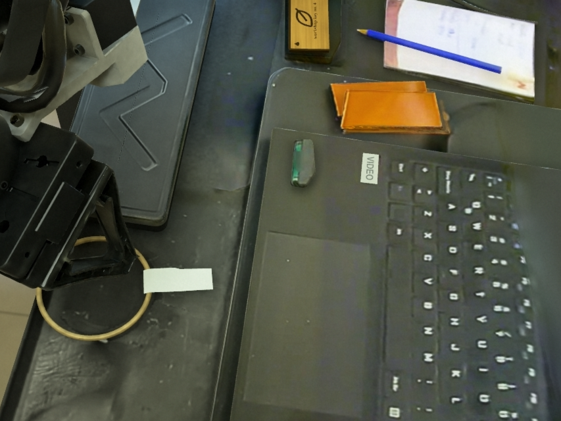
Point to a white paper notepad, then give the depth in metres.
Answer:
[451,30], 0.688 metres

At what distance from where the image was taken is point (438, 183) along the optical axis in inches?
22.20

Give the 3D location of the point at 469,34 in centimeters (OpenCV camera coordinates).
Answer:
(17.9, -16.6, 68.8)

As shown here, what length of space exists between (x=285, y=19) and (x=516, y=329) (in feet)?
1.14

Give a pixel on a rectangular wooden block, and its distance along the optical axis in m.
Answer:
(311,40), 0.657 m

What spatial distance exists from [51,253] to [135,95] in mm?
300

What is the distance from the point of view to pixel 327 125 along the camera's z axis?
0.60m

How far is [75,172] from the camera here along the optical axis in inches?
12.13

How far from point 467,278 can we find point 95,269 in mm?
276

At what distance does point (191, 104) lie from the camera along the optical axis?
60.1cm

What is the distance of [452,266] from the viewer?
20.83 inches

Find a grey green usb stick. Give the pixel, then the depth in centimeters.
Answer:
(300, 175), 54.7 centimeters

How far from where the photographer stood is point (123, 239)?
38.4 centimetres

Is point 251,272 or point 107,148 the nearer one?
point 251,272

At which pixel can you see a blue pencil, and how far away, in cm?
[375,33], 67.4 cm

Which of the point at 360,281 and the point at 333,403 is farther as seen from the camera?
the point at 360,281

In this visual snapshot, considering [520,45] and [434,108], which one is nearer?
[434,108]

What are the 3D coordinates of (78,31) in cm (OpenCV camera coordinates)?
(-9.3, -8.3, 33.7)

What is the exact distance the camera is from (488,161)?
579 millimetres

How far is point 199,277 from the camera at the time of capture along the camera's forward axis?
0.54 m

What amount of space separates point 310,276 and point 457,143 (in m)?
0.18
